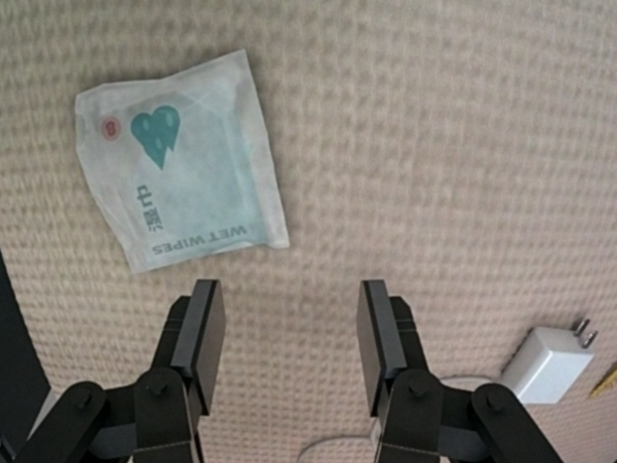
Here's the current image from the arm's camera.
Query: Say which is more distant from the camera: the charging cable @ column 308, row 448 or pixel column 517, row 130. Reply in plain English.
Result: The charging cable @ column 308, row 448 is further.
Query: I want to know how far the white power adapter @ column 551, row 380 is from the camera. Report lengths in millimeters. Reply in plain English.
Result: Approximately 255 millimeters.
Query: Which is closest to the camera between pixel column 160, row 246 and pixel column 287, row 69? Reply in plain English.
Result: That would be pixel column 287, row 69.
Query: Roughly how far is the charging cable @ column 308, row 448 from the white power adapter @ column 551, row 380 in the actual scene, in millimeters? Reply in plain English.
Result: My estimate is 192 millimeters.
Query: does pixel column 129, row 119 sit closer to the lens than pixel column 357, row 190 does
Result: Yes.
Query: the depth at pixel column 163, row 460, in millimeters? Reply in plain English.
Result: I'd say 71 millimeters.
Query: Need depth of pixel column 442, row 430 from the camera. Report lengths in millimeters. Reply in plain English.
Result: 90 millimeters, roughly.
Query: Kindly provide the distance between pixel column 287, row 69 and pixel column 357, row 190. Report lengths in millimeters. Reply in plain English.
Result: Looks like 69 millimeters.
